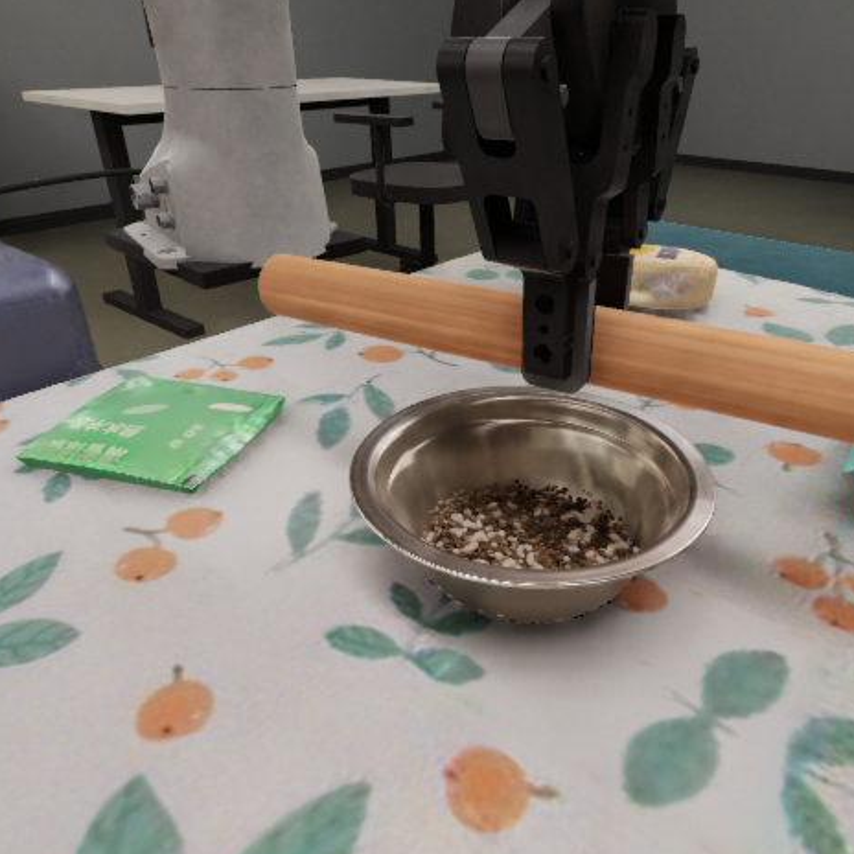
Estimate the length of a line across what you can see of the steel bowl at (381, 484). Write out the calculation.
True size: about 12.3 cm
Edges: (355, 505), (715, 505)
Apparent size = 715 - 355 = 360 px
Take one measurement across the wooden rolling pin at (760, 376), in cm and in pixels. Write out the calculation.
True size: about 2.6 cm
Edges: (753, 421), (768, 335)
Apparent size = sqrt((768 - 753)^2 + (421 - 335)^2) = 87 px
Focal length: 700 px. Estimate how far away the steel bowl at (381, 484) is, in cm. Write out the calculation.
Distance from the camera = focal length * true size / apparent size = 700 * 12.3 / 360 = 23.9 cm
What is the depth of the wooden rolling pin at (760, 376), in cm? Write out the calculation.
Distance from the camera = focal length * true size / apparent size = 700 * 2.6 / 87 = 20.9 cm
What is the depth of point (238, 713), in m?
0.217
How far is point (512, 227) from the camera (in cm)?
19.0
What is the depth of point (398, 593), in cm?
26.4
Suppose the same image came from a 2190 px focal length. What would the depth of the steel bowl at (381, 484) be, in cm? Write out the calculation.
Distance from the camera = focal length * true size / apparent size = 2190 * 12.3 / 360 = 74.8 cm
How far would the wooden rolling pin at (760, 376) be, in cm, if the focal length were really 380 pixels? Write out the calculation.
Distance from the camera = focal length * true size / apparent size = 380 * 2.6 / 87 = 11.4 cm
